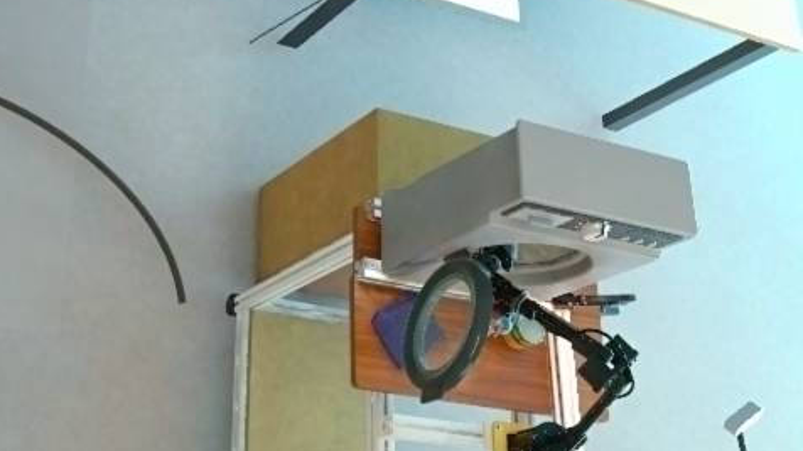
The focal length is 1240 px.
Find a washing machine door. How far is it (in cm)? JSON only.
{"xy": [436, 342], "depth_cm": 220.5}
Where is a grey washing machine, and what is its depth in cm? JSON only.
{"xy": [660, 211], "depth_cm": 216.3}
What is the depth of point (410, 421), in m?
2.29
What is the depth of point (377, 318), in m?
2.38
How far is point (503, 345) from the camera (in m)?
2.51
